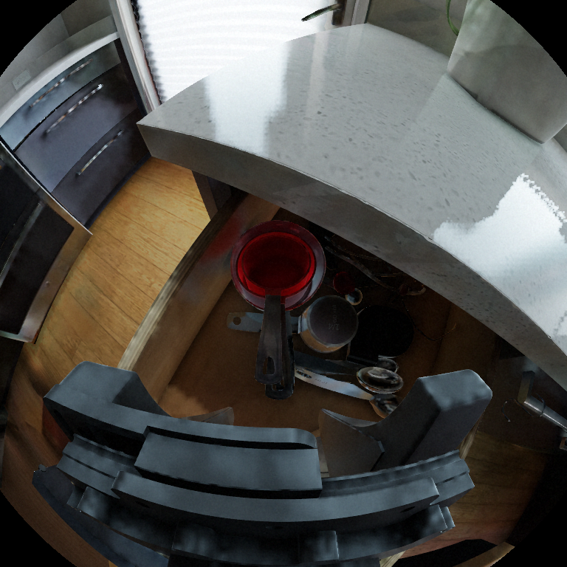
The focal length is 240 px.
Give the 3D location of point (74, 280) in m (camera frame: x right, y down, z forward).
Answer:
(-1.185, -0.019, 1.009)

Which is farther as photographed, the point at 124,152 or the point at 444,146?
the point at 124,152

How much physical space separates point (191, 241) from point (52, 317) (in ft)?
3.225

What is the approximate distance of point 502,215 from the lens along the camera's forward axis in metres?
0.108

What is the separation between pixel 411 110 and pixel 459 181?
0.078 m

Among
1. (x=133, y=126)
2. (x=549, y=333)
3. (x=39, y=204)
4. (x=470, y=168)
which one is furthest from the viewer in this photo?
(x=133, y=126)

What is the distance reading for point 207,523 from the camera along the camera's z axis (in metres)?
0.022

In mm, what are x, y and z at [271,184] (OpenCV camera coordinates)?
(-7, -54, 124)

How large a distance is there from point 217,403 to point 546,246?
32.1cm

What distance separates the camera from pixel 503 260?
0.096 metres

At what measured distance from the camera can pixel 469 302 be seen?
0.113 meters

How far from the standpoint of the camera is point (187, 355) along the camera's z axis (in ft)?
0.731

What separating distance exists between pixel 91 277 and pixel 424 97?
1.463m

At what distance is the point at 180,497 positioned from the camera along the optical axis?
0.021m

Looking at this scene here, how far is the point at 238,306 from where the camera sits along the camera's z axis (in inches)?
9.53

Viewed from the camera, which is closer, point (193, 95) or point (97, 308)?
point (193, 95)

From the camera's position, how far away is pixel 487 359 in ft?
0.478
